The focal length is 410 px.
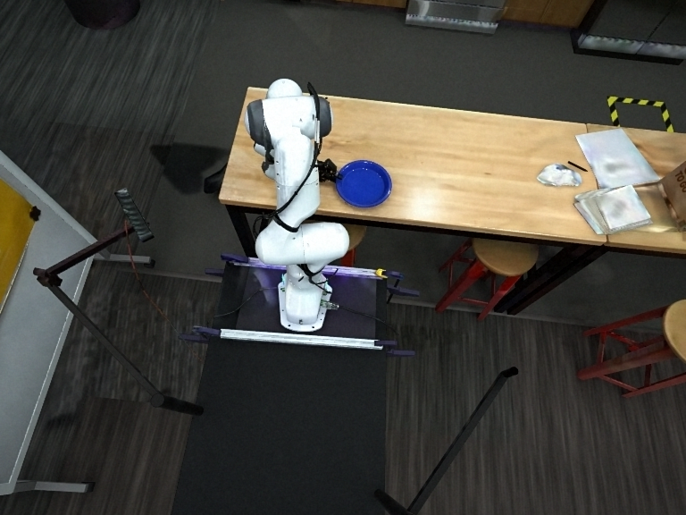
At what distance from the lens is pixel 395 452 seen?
216.7cm

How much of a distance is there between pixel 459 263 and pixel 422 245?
0.845ft

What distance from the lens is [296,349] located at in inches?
54.64

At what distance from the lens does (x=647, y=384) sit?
86.79 inches

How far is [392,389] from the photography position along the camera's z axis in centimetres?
229.8

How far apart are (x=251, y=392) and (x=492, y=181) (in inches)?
48.30

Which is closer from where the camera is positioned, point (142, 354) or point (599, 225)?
point (599, 225)

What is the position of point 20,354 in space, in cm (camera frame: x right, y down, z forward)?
(-139.9, 42.1, 179.3)

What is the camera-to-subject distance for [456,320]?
2481mm

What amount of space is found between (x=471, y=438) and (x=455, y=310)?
27.96 inches

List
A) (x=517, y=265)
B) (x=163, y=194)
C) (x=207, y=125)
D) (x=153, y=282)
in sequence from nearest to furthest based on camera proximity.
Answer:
(x=517, y=265) < (x=153, y=282) < (x=163, y=194) < (x=207, y=125)

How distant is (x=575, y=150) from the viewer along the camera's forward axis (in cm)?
177.0

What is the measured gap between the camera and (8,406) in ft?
5.716

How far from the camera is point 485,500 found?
82.57 inches

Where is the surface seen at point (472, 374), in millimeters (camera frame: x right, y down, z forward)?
(741, 665, 2354)

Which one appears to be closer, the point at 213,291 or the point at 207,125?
the point at 213,291

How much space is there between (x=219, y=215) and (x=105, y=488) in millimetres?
1599
